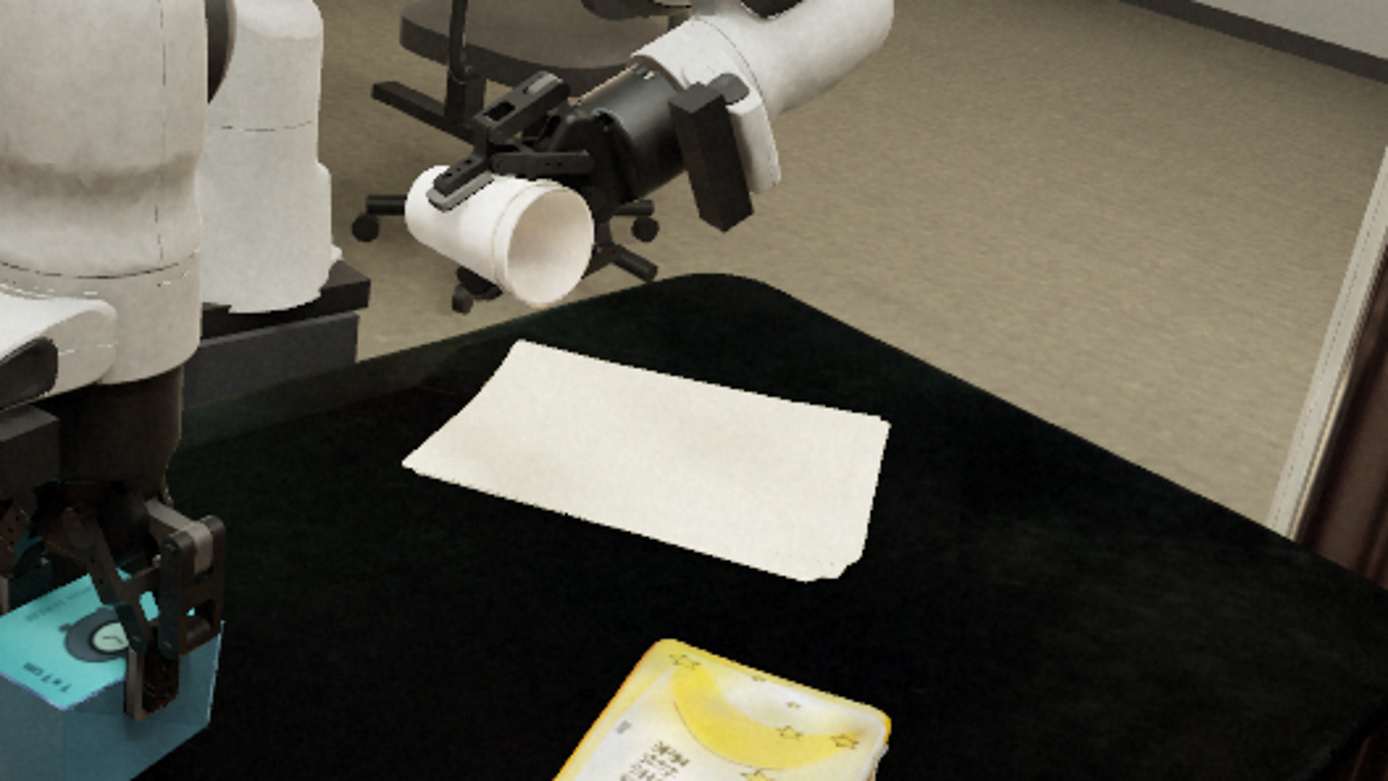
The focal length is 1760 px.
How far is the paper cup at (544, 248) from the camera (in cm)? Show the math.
Actual size ≈ 7.4 cm
Edge pixels: (544, 189), (544, 307)
Apparent size = 307 - 189 = 118 px
Depth = focal length × actual size / apparent size = 1760 × 7.4 / 118 = 110.4 cm
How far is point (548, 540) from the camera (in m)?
1.140
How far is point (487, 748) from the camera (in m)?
0.940
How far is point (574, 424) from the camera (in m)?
1.280
